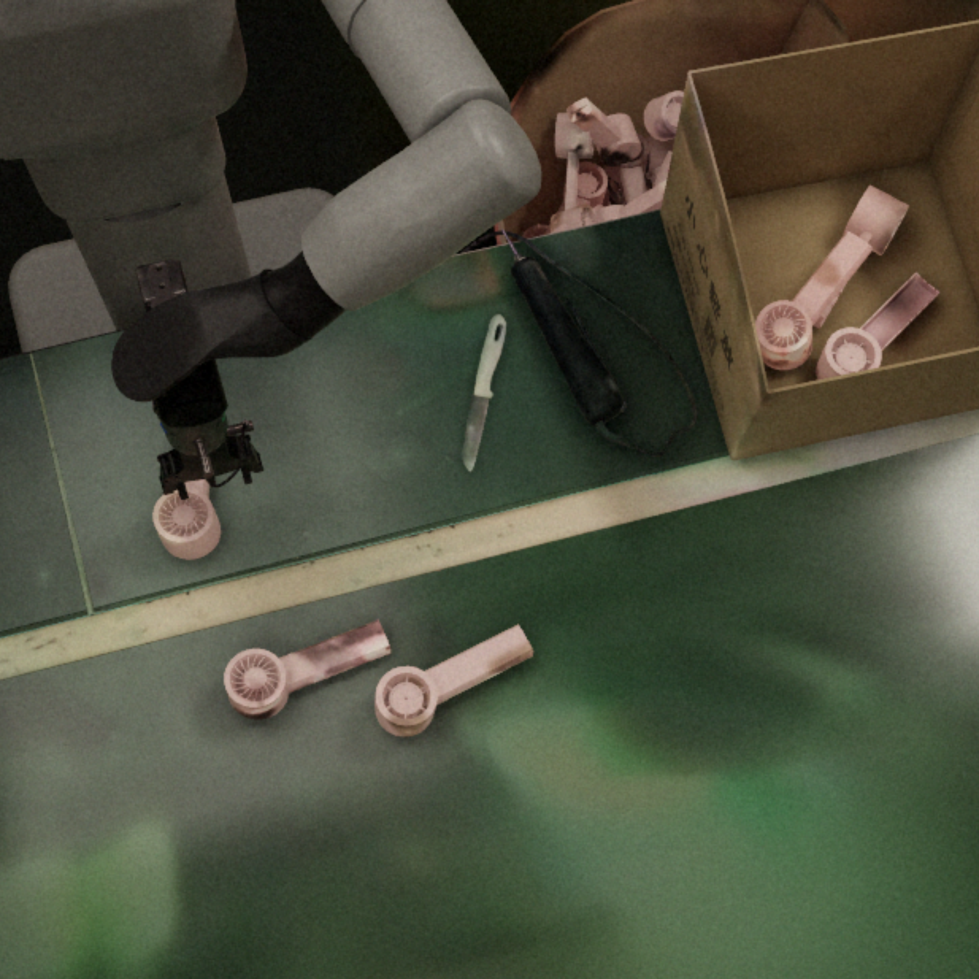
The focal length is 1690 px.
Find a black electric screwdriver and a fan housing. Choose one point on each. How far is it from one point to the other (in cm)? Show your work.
Black electric screwdriver: pixel (594, 378), depth ~ 178.7 cm
Fan housing: pixel (876, 207), depth ~ 183.8 cm
Offset across the image ~ 36.2 cm
Depth offset = 183.8 - 178.7 = 5.1 cm
Total distance = sqrt(offset across the image**2 + depth offset**2) = sqrt(36.2**2 + 5.1**2) = 36.6 cm
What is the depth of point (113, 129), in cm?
148.2
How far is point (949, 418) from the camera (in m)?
1.851
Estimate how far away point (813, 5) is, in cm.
229.3
